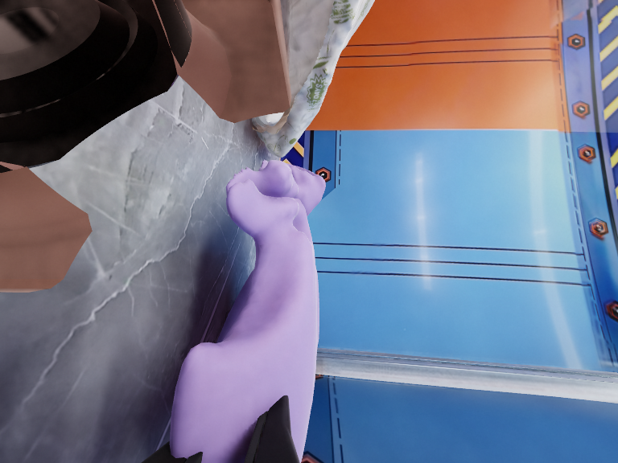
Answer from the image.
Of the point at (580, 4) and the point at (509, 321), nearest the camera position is the point at (509, 321).
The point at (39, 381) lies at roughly 3.1 inches from the camera.
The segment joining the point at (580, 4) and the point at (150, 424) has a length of 48.4 inches.
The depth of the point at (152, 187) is 4.9 inches.
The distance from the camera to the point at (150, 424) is 5.2 inches.
